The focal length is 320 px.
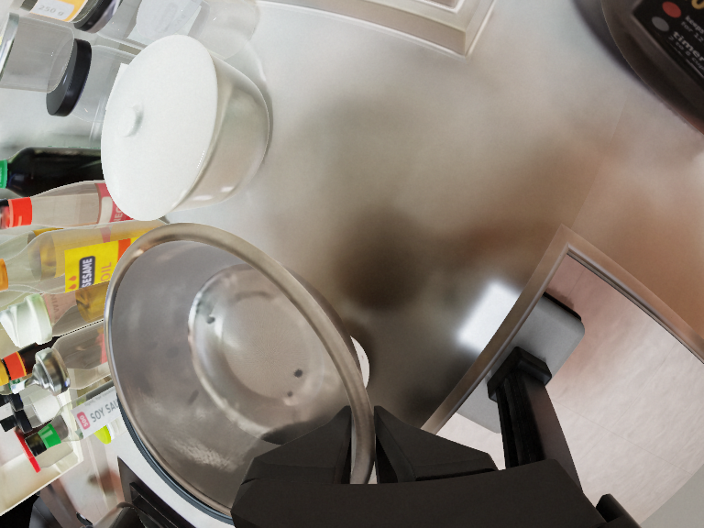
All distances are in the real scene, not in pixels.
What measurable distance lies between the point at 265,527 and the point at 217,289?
178 millimetres

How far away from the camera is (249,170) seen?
295mm

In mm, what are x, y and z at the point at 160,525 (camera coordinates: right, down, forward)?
(-555, 760, 605)

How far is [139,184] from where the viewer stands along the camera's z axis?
233mm

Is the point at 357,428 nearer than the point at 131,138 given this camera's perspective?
Yes

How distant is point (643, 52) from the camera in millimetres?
146

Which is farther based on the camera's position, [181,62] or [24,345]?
[24,345]

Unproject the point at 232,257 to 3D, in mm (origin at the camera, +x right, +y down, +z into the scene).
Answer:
(-68, -4, 177)

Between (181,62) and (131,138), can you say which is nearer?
(181,62)

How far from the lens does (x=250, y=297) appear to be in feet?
0.656

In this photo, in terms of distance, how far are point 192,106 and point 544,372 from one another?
0.951 m

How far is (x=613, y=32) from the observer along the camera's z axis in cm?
17.2

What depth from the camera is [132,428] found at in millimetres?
305

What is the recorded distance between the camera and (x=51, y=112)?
225mm

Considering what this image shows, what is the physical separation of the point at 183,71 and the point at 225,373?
0.238 metres

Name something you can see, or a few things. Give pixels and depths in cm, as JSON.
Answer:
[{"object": "clear jar", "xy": [52, 53], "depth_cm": 17.9}, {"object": "soy sauce bottle", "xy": [74, 424], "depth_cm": 32.4}, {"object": "white lidded container", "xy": [151, 112], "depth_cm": 21.2}]

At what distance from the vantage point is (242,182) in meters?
0.301

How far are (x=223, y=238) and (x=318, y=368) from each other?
10.8 cm
